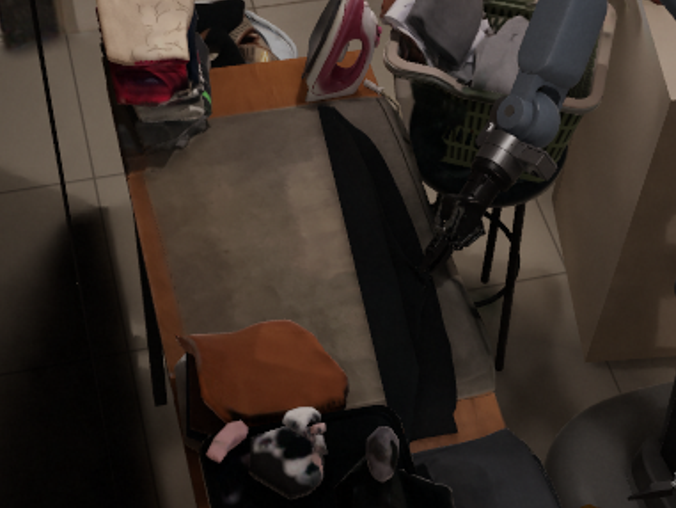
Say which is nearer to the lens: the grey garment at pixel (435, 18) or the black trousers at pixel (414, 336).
the black trousers
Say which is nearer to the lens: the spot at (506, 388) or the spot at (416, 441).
the spot at (416, 441)
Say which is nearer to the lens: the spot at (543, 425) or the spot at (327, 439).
the spot at (327, 439)
